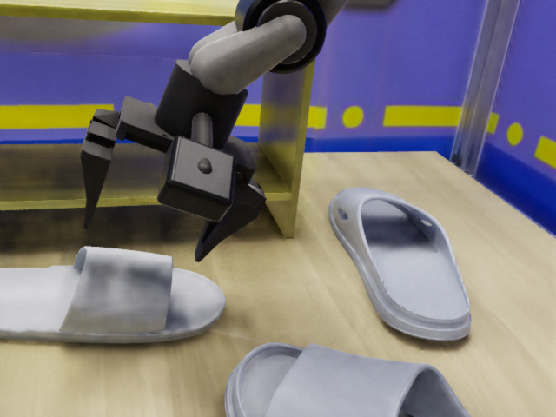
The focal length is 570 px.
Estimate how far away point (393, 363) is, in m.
0.368
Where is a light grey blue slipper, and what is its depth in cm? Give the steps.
Position in the image: (167, 301)
Edge pixels: (112, 248), (112, 343)
Size in the image = 343 - 248 = 95 px
Real size: about 8.2 cm
Depth = focal length * real size / size in the image = 570 * 8.2 / 95 = 49.2 cm
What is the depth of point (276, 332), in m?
0.482
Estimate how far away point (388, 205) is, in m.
0.696
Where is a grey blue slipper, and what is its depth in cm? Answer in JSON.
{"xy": [405, 287], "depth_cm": 53.0}
